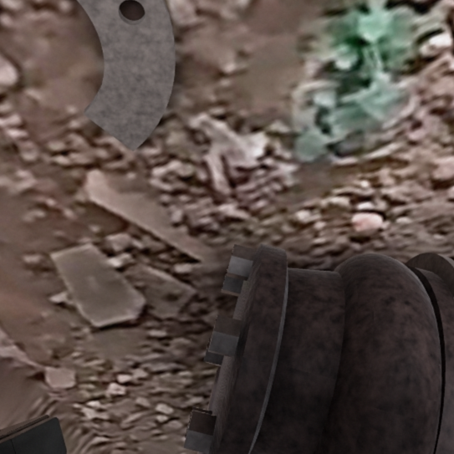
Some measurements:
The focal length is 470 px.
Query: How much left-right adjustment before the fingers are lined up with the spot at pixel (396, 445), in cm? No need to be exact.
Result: Around 3 centimeters to the right.
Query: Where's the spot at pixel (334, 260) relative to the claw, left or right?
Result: I'd say right.
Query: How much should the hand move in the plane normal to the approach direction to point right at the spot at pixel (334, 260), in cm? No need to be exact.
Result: The gripper should go 3 centimeters to the right and 3 centimeters down.
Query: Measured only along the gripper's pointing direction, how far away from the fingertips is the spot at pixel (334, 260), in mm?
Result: Close to 97 millimeters.
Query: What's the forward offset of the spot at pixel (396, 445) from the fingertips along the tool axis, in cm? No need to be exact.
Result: Something like 1 centimeter.
